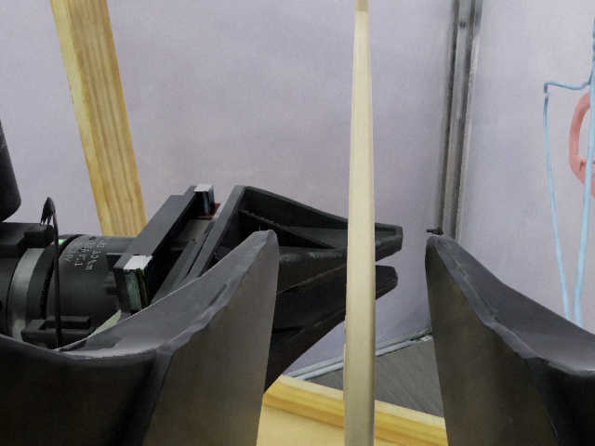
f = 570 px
* **the blue wire hanger located at <582, 250> side relative to gripper (left/right):** right
* **point <109, 151> side relative to gripper (left/right):** left
* **point <98, 142> side relative to gripper (left/right):** left
* **point <291, 205> side relative to gripper (left/right):** left
* **the blue wire hanger located at <582, 250> ahead of fingertips along the tool axis:** 2.7 in
* **point <291, 205> forward offset from fingertips along the gripper's pointing direction:** 3.0 in
